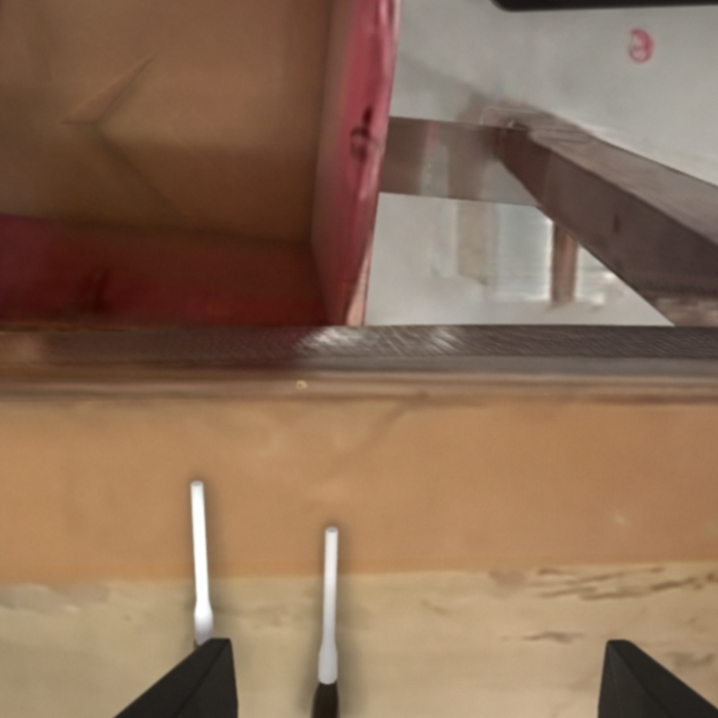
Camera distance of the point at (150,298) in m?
0.312 metres
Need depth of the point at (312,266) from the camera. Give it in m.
0.325 metres
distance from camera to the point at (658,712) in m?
0.083 metres
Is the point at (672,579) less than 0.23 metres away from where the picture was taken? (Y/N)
Y
